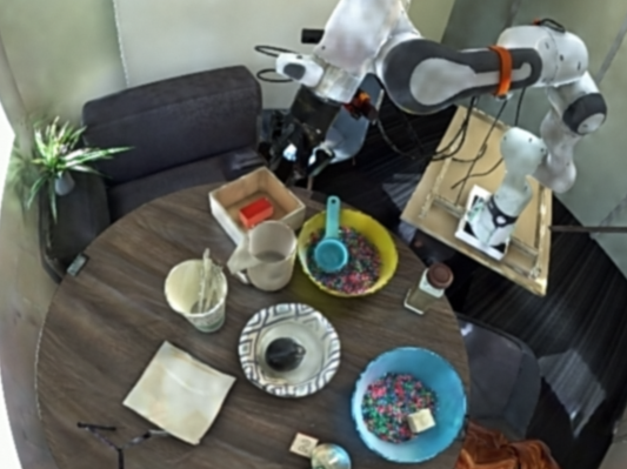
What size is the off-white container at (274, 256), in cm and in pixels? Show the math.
Actual size ~ 9.6 cm
Opposite edges: (242, 238), (291, 271)
Size in the image = sqrt((291 - 242)**2 + (271 - 238)**2) = 59 px
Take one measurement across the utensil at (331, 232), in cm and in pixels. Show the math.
Actual size ~ 13.9 cm
Opposite edges: (331, 196), (331, 272)
Size in the image = 272 - 196 = 76 px
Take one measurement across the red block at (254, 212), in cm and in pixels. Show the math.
Actual size ~ 6.6 cm
Opposite edges: (241, 220), (271, 204)
Size in the image = sqrt((271 - 241)**2 + (220 - 204)**2) = 34 px
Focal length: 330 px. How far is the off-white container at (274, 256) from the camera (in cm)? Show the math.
Distance = focal length * actual size / size in the image = 330 * 9.6 / 59 = 53.7 cm
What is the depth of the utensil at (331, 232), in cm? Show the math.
Distance = focal length * actual size / size in the image = 330 * 13.9 / 76 = 60.4 cm
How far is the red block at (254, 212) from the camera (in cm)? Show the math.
Distance = focal length * actual size / size in the image = 330 * 6.6 / 34 = 64.1 cm
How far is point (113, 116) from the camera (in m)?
1.253
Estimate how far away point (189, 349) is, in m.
0.452
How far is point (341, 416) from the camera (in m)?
0.416
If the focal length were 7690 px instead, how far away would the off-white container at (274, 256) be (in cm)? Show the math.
Distance = focal length * actual size / size in the image = 7690 * 9.6 / 59 = 1251.3 cm
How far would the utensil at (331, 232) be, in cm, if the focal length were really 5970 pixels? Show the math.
Distance = focal length * actual size / size in the image = 5970 * 13.9 / 76 = 1091.9 cm
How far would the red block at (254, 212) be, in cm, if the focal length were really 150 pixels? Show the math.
Distance = focal length * actual size / size in the image = 150 * 6.6 / 34 = 29.1 cm
